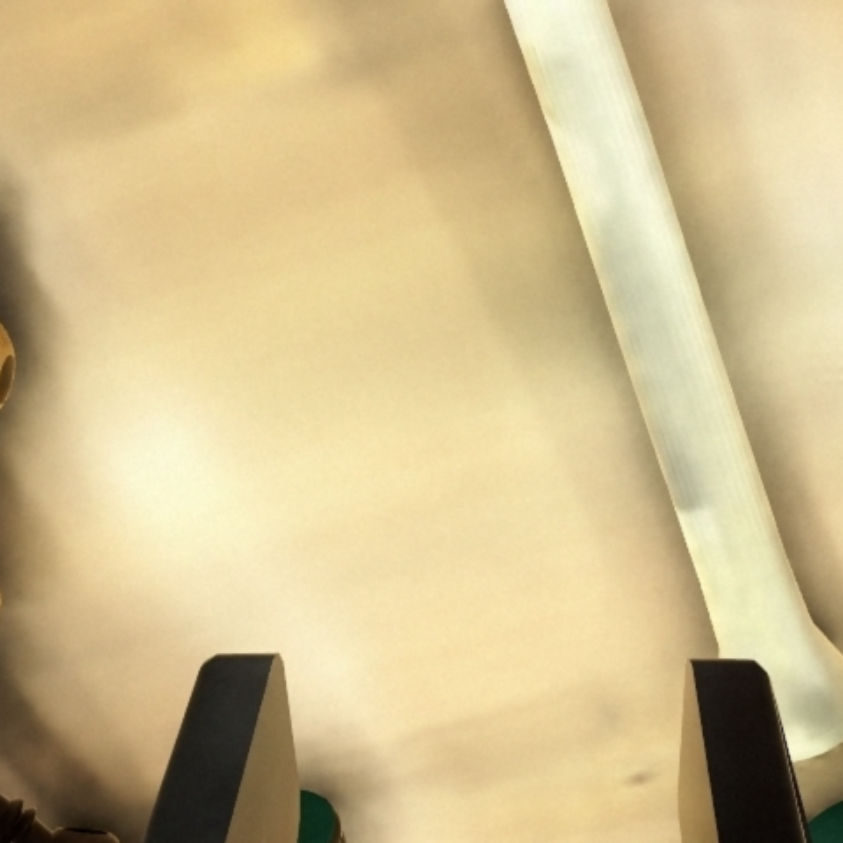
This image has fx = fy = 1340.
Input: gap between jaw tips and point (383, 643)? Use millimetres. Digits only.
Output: 101
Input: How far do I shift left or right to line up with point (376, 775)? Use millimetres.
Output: left 23
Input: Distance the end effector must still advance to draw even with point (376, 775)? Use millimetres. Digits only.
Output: 72
